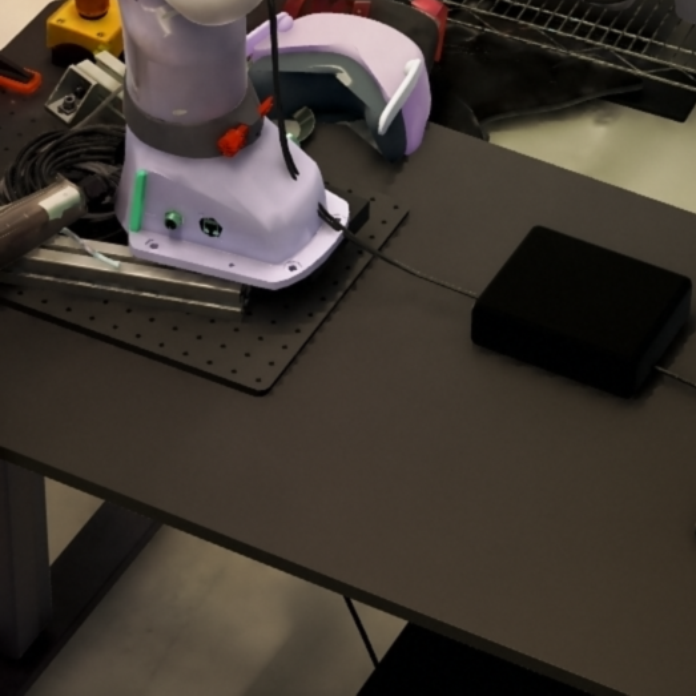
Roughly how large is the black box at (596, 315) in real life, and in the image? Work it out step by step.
True size ~ 17.7 cm
Endpoints: (492, 278), (670, 342)
Size in pixels = sqrt((670 - 492)**2 + (342 - 278)**2) = 189 px
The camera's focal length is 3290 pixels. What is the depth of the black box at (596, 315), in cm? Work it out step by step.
Depth = focal length * true size / size in pixels = 3290 * 17.7 / 189 = 308.1 cm
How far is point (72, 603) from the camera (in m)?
3.74
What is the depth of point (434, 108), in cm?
441.2
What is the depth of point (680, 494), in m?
2.96
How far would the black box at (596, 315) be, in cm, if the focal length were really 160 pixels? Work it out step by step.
Depth = focal length * true size / size in pixels = 160 * 17.7 / 189 = 15.0 cm
